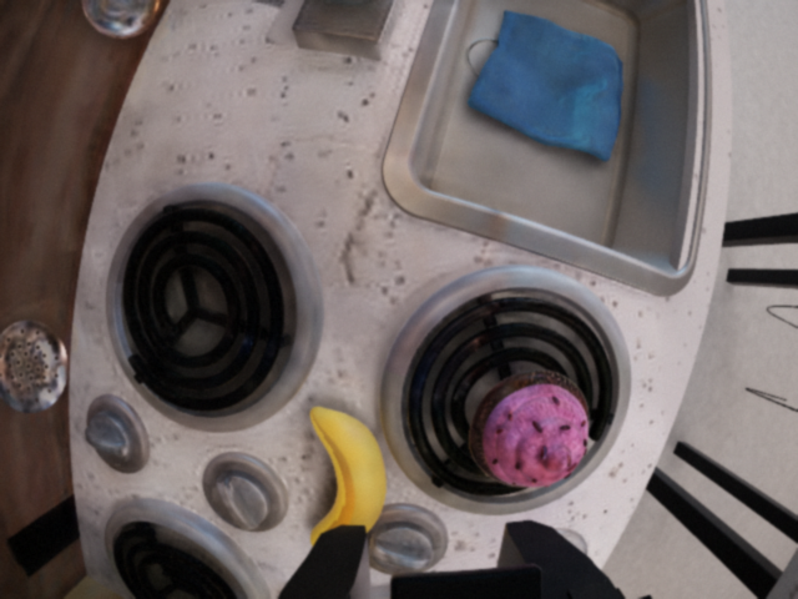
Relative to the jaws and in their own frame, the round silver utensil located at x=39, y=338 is 21.5 cm left, 4.7 cm up and 6.3 cm forward.
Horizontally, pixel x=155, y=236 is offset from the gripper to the left.
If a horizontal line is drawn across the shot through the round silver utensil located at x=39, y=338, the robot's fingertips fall below it.
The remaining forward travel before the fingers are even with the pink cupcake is 2.6 cm.
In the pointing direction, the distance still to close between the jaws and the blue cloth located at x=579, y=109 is 15.1 cm.
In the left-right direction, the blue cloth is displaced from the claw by 11.5 cm right.
